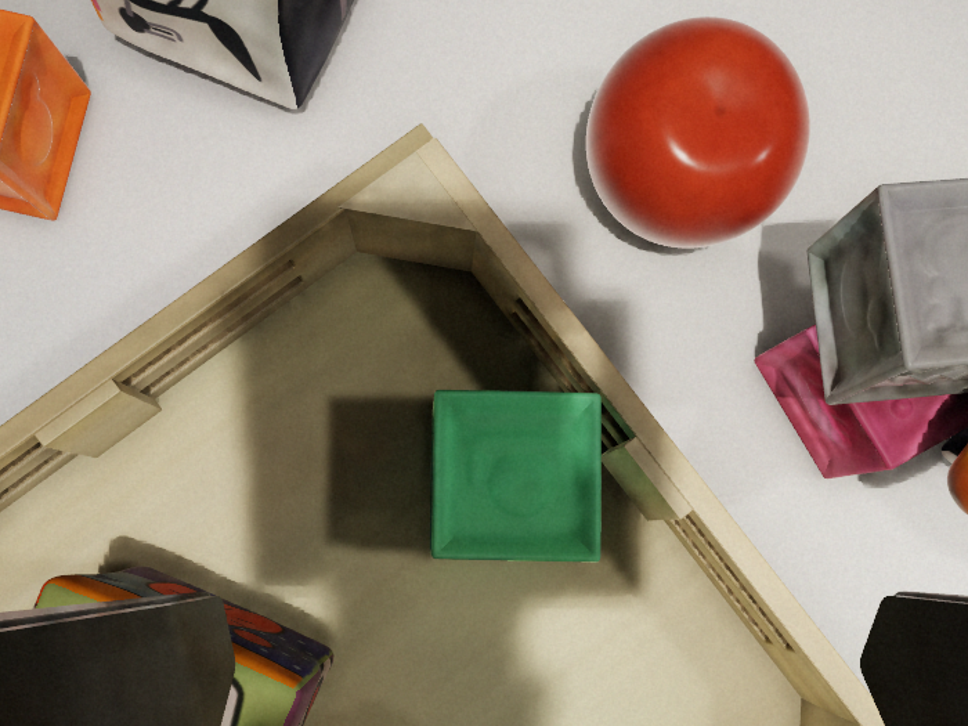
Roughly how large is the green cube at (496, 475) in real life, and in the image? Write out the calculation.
Real span ~ 5.5 cm
Endpoints: (430, 474), (601, 477)
Span in pixels = sqrt((601 - 430)**2 + (477 - 474)**2) = 171 px
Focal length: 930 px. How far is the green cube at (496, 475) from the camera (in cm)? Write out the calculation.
Depth = focal length * real span / span in pixels = 930 * 5.5 / 171 = 29.9 cm
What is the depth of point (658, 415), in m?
0.361
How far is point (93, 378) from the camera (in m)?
0.301
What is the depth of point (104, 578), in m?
0.287
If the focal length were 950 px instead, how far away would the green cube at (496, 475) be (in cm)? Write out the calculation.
Depth = focal length * real span / span in pixels = 950 * 5.5 / 171 = 30.6 cm
